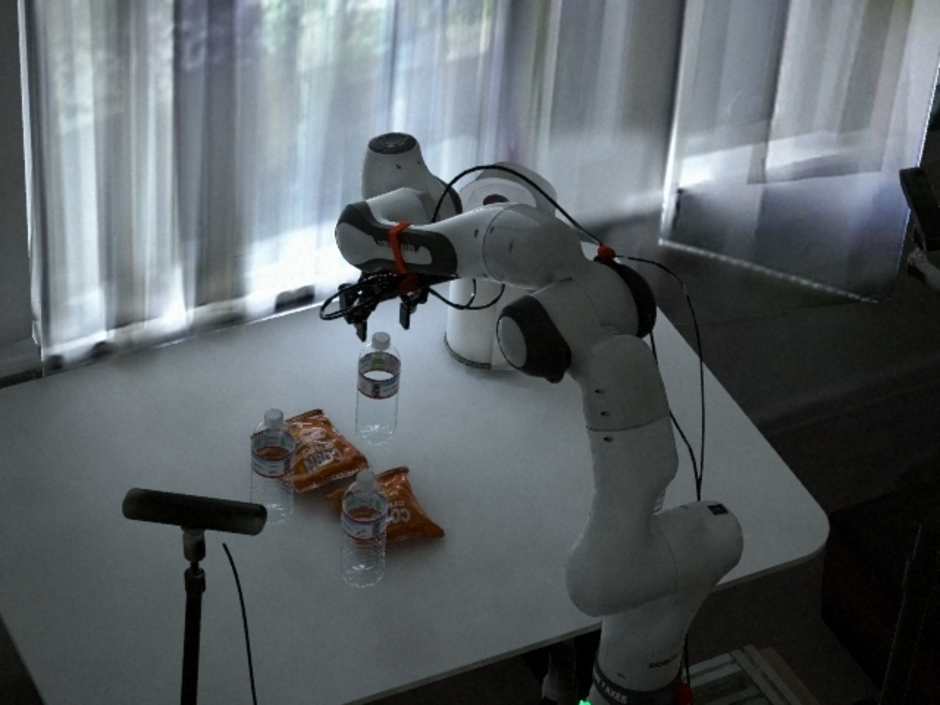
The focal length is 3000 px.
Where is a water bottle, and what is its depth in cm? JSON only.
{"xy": [379, 401], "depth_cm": 450.4}
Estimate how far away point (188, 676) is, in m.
3.578
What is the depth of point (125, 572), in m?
4.335
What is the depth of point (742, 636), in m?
5.348
